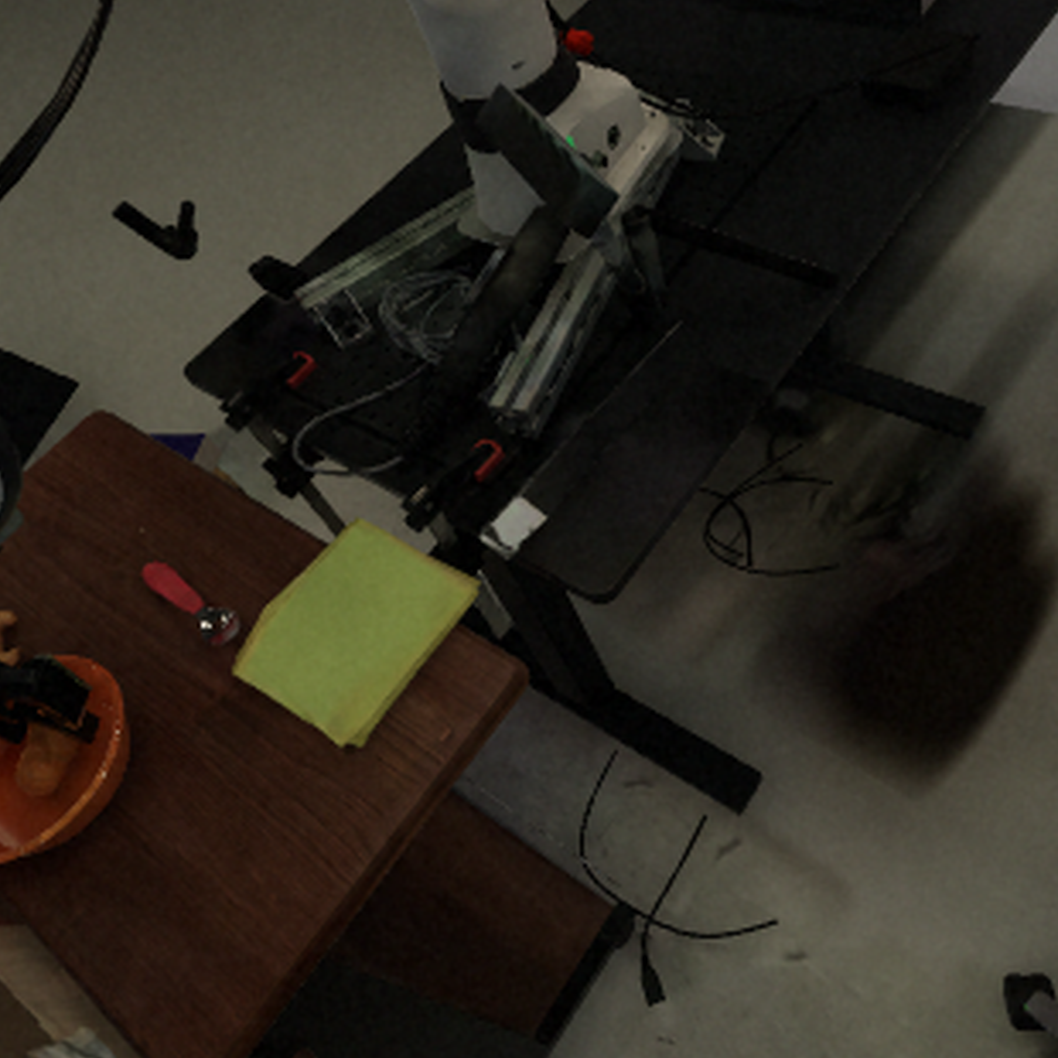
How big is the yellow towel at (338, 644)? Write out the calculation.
Actual span ≈ 15.8 cm
Endpoints: (290, 709), (412, 546)
Apparent span = √((412 − 290)² + (709 − 546)²) = 204 px
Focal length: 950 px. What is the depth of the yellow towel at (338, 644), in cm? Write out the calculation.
Distance from the camera = focal length × actual span / apparent span = 950 × 15.8 / 204 = 73.6 cm
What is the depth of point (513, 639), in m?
1.59
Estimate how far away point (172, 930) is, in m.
0.65
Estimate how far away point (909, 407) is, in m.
1.70
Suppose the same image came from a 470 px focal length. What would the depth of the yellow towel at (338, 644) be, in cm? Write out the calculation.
Distance from the camera = focal length × actual span / apparent span = 470 × 15.8 / 204 = 36.4 cm
